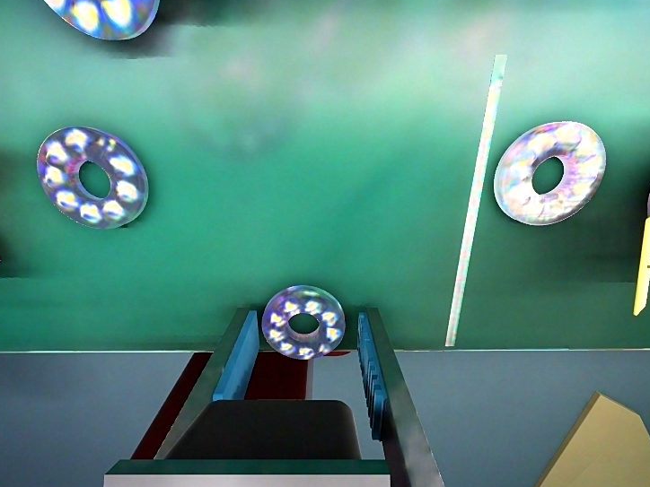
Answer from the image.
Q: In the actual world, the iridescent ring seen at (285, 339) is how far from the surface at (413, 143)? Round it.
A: 11 cm.
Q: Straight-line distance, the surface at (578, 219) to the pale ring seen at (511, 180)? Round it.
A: 4 cm.
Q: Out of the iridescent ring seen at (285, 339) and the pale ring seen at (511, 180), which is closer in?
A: The pale ring.
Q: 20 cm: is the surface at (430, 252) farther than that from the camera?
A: No.
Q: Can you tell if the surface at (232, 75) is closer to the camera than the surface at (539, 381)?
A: Yes.
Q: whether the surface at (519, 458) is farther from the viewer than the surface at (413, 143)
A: Yes.
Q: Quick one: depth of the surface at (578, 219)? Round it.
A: 12 cm.
